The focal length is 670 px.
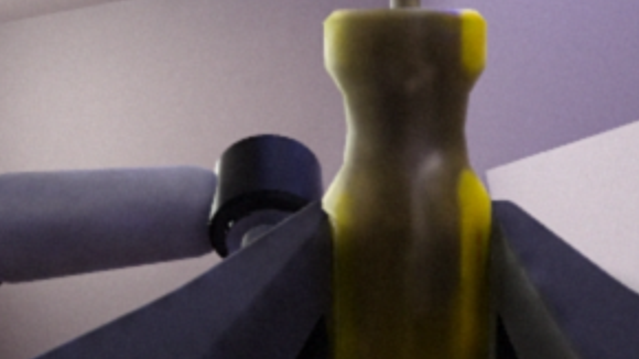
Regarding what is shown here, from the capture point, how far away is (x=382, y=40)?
0.066 metres

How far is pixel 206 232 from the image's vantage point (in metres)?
0.382

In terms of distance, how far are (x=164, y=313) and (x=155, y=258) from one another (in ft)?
1.155

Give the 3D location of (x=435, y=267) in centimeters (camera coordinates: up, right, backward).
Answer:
(-0.9, 1.2, -7.0)

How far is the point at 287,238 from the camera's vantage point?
6.6 cm

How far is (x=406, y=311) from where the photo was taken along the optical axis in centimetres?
7.1

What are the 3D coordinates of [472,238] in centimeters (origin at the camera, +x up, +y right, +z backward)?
(-0.7, 1.7, -7.3)

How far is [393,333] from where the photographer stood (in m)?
0.072

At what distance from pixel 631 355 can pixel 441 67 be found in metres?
0.037

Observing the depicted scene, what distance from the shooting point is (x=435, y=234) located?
0.226 ft

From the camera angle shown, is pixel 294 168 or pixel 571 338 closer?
pixel 571 338

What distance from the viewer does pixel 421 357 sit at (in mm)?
71

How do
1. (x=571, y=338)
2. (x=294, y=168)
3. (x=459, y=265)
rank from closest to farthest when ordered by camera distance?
(x=571, y=338) → (x=459, y=265) → (x=294, y=168)

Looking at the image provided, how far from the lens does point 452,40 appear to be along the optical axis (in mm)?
67

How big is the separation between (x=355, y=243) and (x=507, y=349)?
2.1 centimetres
